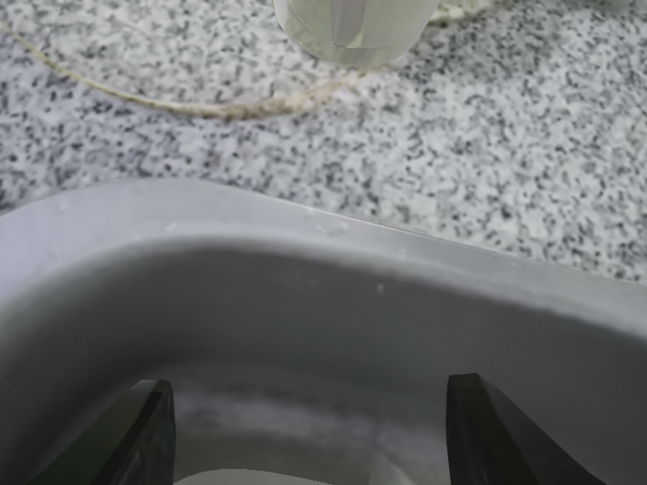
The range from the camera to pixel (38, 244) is 22cm.
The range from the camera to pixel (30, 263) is 22cm.
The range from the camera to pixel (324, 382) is 34cm.
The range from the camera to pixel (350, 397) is 35cm.
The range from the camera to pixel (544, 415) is 33cm.
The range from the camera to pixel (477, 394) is 9cm.
